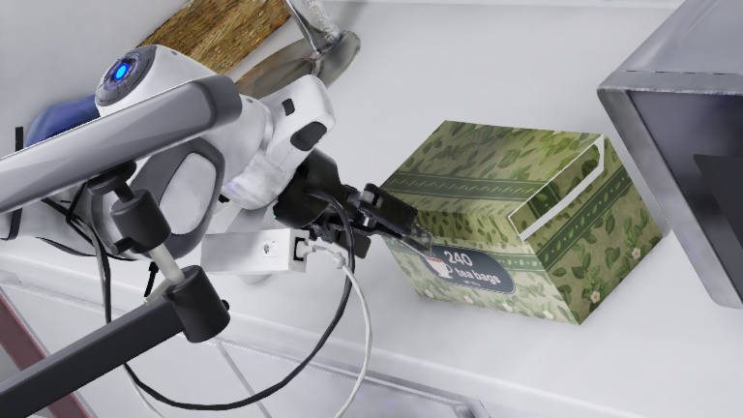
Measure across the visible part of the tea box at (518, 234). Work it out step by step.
Actual size ≈ 17.7 cm
Edge pixels: (512, 313), (528, 128)
Size in the image = √((528 − 512)² + (313 − 128)²) = 186 px
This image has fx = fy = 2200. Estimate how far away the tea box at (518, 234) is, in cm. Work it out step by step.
Distance = focal length × actual size ÷ size in the image = 2200 × 17.7 ÷ 186 = 209.4 cm
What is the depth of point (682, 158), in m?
1.784
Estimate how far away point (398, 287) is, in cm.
227.4
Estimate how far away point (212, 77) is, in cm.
126.5
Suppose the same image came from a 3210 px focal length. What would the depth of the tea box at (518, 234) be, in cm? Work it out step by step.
Distance = focal length × actual size ÷ size in the image = 3210 × 17.7 ÷ 186 = 305.5 cm
